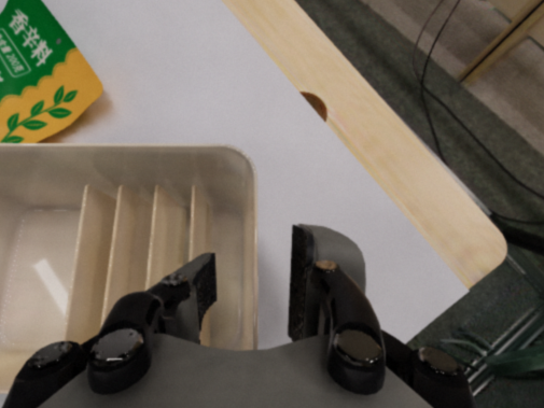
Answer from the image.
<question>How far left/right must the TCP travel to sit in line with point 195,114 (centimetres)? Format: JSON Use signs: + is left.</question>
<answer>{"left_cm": 6.5}</answer>
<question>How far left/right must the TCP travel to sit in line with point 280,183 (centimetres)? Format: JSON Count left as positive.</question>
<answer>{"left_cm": -2.3}</answer>
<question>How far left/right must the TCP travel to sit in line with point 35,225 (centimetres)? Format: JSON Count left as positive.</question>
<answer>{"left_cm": 20.5}</answer>
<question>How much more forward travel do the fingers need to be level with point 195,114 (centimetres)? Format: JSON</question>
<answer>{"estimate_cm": 15.2}</answer>
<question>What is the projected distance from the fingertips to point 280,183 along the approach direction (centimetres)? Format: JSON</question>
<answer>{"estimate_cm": 11.5}</answer>
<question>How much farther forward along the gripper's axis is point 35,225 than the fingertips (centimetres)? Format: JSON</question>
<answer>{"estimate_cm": 8.8}</answer>
